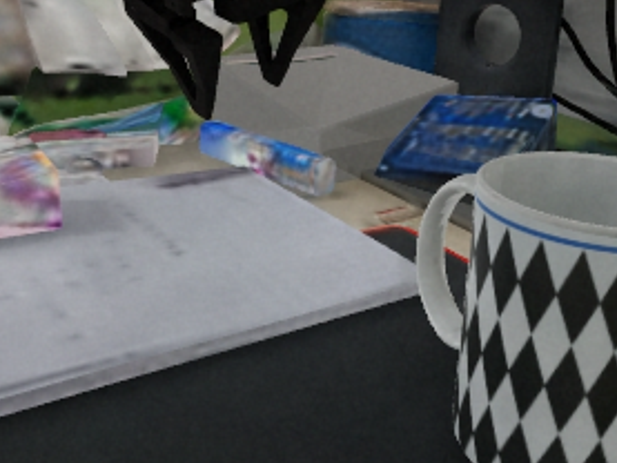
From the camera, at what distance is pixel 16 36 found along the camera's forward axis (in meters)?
0.57

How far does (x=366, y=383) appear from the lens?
289mm

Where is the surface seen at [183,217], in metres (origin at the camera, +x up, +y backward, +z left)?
(0.008, -0.429, 0.065)

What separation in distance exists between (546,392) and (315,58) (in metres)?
0.45

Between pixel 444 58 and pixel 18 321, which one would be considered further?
pixel 444 58

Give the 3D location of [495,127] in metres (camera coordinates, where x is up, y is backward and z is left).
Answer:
(0.068, -0.487, -0.122)

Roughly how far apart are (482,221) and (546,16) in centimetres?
37.6

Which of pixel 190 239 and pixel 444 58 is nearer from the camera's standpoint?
pixel 190 239

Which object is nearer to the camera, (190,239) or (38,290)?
(38,290)

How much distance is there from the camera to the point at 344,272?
36.5cm

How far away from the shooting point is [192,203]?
45.0cm

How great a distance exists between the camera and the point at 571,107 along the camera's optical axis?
1.972 feet

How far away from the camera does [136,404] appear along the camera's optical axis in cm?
27.8

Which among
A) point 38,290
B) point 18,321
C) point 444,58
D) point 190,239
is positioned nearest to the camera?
point 18,321

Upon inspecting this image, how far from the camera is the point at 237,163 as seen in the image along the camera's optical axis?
54.1 centimetres

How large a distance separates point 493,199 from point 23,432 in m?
0.17

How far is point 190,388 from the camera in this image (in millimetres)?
287

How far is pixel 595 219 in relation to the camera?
10.33 inches

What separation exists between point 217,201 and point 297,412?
204 millimetres

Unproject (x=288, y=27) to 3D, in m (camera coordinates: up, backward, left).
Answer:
(0.128, -0.485, 0.011)

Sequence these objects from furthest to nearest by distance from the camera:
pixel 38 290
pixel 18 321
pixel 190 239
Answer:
pixel 190 239 → pixel 38 290 → pixel 18 321

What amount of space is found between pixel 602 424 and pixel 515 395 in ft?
0.08

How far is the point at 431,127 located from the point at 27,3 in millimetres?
293
